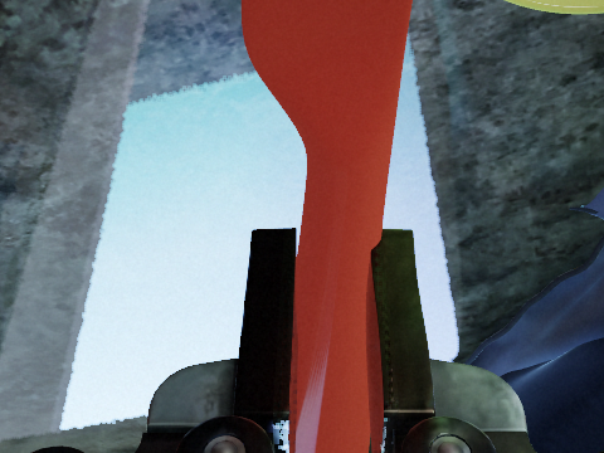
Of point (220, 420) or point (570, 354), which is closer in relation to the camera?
point (220, 420)

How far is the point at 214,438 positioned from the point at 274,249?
36 mm

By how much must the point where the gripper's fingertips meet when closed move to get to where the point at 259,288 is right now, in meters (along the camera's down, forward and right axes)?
(0.002, -0.017, -0.011)

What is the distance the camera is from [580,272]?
1.114 ft

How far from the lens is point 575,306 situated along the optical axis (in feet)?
1.177

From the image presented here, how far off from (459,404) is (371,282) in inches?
0.92

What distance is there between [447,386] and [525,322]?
0.262m

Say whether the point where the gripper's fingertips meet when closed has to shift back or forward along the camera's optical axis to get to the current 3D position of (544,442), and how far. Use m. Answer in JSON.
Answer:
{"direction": "forward", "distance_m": 0.202}

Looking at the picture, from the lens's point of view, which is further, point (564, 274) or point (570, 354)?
point (570, 354)

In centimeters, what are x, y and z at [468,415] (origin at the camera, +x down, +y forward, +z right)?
(2.5, 11.4, 2.2)

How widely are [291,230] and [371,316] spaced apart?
1.9 cm

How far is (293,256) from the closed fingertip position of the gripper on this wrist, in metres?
0.014

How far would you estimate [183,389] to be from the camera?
0.117m

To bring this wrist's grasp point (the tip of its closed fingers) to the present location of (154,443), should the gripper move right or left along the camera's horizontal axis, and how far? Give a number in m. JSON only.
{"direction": "left", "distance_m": 0.024}

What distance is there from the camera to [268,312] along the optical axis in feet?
0.406

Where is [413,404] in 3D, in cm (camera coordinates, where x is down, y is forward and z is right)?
(2.3, 11.2, 1.4)

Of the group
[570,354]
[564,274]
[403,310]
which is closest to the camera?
[403,310]

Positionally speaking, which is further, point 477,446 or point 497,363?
point 497,363

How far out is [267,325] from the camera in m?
0.122

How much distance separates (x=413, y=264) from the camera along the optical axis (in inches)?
5.14

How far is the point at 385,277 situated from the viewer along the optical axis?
0.128 m

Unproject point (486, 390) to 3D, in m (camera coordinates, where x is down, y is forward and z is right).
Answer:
(0.022, 0.116, 0.025)

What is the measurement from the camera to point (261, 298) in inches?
4.95

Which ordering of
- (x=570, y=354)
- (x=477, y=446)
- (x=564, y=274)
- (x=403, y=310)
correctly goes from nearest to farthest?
(x=477, y=446) < (x=403, y=310) < (x=564, y=274) < (x=570, y=354)

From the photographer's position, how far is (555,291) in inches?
13.95

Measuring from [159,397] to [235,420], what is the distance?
0.048ft
